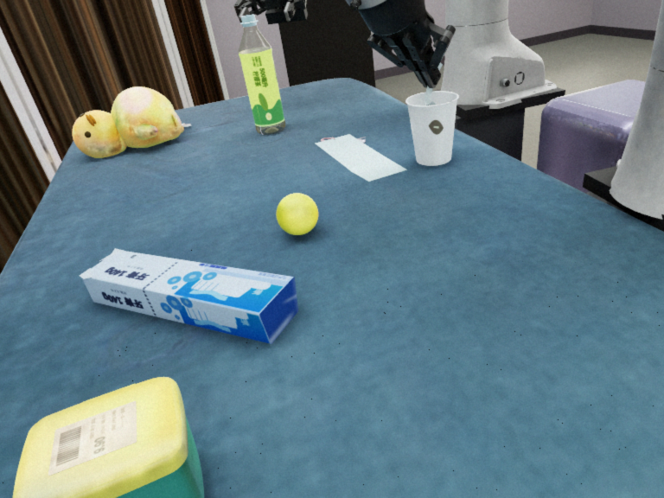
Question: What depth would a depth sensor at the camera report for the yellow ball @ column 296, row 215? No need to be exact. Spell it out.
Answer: Fifty-six centimetres

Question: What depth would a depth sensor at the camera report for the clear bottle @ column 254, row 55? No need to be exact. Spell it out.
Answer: Eighty-eight centimetres

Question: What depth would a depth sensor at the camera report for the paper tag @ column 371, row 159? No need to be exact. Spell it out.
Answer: Seventy-seven centimetres

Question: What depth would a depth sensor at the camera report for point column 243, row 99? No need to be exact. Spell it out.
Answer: One hundred twenty-five centimetres

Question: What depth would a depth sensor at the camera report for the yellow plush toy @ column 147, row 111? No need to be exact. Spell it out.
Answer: Ninety-four centimetres

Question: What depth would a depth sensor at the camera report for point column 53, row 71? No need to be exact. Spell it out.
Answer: One hundred forty centimetres

